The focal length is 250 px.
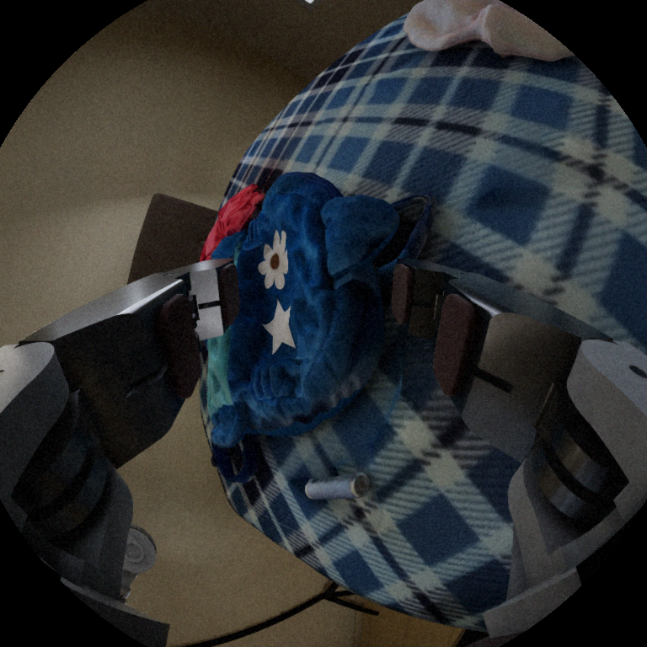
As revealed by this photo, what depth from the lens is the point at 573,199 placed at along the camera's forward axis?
0.291 ft

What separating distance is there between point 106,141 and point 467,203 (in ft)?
3.929

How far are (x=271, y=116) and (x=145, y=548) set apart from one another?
1.949 m

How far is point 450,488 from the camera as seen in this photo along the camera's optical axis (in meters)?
0.129

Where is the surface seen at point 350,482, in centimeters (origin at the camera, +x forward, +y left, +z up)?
(16.7, -2.0, -12.1)

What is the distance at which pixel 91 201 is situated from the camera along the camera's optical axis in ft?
1.717

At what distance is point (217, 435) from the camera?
0.263m

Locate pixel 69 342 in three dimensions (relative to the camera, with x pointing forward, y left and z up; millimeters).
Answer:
(32, 50, -4)

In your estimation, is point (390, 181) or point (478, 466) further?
point (390, 181)

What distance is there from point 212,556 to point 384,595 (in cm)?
84.9

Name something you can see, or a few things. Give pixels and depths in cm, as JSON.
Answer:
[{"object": "pale blue thread spool", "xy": [347, 485], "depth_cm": 16.7}]

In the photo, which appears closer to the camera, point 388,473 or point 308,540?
point 388,473

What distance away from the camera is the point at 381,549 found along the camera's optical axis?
0.151m

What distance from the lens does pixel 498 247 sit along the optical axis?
5.14 inches

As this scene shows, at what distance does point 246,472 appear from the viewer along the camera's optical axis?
0.288 m

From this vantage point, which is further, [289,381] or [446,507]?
[289,381]

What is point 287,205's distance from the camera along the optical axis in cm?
20.4

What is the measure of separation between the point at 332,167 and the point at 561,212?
24.9 cm
